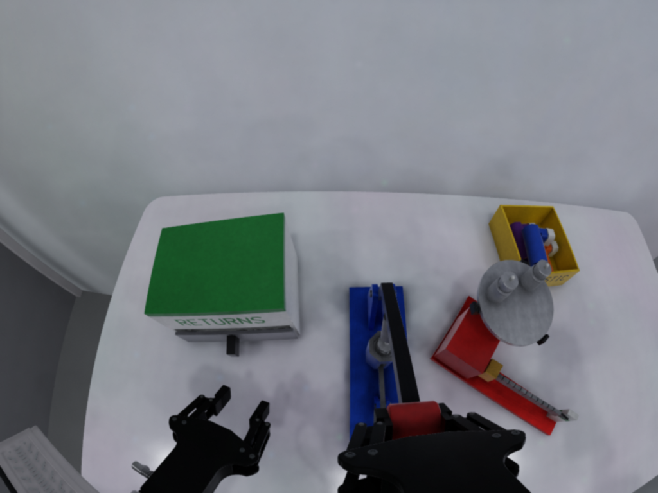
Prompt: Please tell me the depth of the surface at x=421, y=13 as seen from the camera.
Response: Around 25.0 centimetres.

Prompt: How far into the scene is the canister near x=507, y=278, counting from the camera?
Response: About 25.5 centimetres from the camera.

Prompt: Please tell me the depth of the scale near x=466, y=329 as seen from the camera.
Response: Roughly 32.2 centimetres.

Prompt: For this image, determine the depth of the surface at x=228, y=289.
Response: The surface at x=228, y=289 sits about 30.7 centimetres away.

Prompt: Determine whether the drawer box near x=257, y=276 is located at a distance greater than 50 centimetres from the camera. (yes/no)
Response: No

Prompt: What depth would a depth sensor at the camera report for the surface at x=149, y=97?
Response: Somewhere near 35.1 centimetres.

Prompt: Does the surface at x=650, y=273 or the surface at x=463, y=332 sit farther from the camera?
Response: The surface at x=650, y=273 is the more distant one.

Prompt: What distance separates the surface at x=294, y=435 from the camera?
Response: That's 32.0 centimetres.

